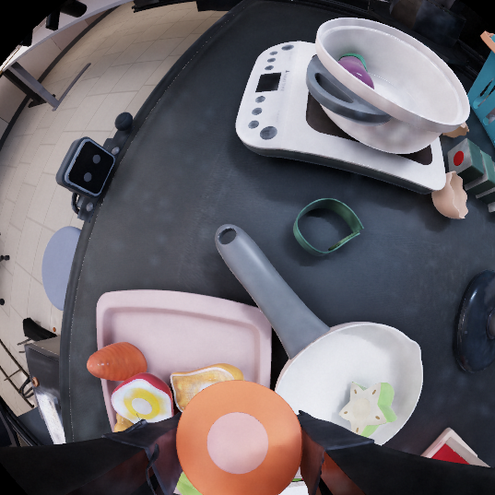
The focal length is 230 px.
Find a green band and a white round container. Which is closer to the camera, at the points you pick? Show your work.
Green band: at (356, 223), depth ≈ 15.5 cm
White round container: at (417, 115), depth ≈ 8.2 cm
Depths: 8.2 < 15.5
Closer to the camera: white round container
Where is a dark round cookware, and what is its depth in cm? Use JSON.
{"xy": [475, 325], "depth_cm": 14.7}
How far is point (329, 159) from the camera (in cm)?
14.5
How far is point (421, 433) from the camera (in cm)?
15.3
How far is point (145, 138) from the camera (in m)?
0.18
